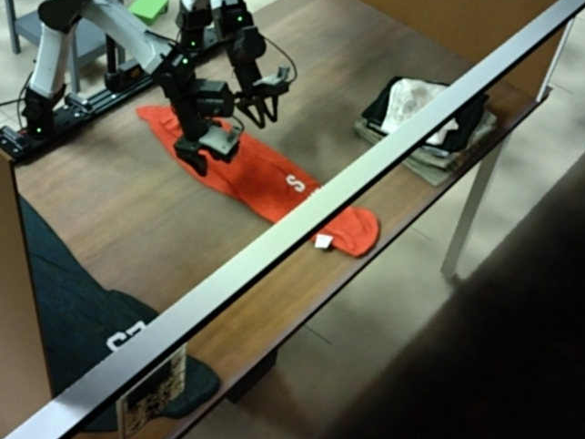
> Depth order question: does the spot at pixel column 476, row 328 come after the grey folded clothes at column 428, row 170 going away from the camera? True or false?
True.
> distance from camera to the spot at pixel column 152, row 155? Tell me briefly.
About 1.92 meters.
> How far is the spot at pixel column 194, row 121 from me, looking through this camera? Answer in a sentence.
That's 1.70 meters.
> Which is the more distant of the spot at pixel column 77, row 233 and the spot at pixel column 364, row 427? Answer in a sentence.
I'd go with the spot at pixel column 364, row 427.
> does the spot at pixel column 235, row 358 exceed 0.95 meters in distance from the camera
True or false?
True.
